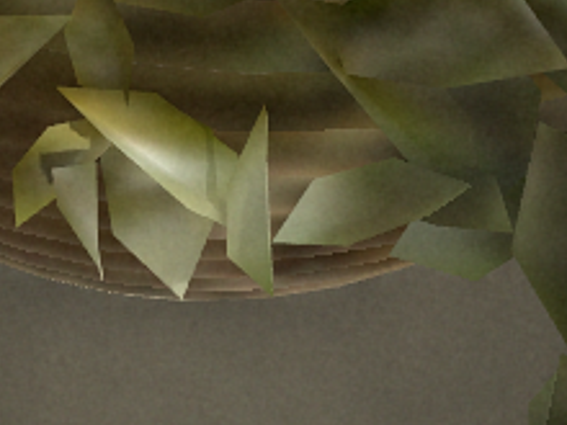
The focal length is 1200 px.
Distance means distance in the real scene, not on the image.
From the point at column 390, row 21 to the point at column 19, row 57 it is 19 mm.
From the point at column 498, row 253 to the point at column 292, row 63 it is 21 mm.
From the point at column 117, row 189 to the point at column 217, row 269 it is 86 mm.
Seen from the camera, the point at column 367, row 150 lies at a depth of 103 mm.
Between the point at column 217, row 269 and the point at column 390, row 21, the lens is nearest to the point at column 390, row 21.
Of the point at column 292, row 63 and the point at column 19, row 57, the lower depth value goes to the point at column 19, row 57.
